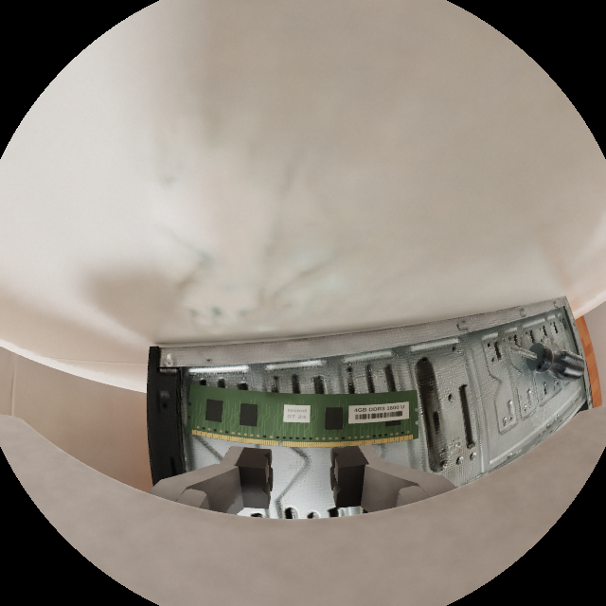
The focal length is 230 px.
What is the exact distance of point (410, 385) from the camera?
0.122 m

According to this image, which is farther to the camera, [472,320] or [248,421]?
[472,320]

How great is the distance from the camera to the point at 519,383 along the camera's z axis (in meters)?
0.118

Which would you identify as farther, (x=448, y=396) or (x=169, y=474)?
(x=448, y=396)

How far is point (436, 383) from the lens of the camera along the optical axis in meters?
0.125

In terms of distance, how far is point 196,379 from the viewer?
0.123 meters

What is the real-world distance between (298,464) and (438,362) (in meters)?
0.106

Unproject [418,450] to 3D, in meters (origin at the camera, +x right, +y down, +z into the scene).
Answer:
(0.067, 0.086, 0.104)

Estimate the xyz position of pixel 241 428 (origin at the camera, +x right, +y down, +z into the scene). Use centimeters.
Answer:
(-3.3, 6.8, 10.9)

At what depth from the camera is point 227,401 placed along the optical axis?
4.53 inches

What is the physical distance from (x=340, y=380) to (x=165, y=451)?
0.356 feet

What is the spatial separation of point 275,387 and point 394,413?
7.0 centimetres

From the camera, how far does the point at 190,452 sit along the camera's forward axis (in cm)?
10.2

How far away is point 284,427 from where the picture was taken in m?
0.110

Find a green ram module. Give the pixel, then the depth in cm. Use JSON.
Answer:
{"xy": [257, 410], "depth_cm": 11.3}

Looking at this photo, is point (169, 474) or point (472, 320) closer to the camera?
point (169, 474)

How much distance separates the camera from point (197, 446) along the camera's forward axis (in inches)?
4.09

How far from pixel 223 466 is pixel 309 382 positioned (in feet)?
0.249

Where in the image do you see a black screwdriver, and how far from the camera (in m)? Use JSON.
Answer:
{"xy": [543, 352], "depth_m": 0.106}
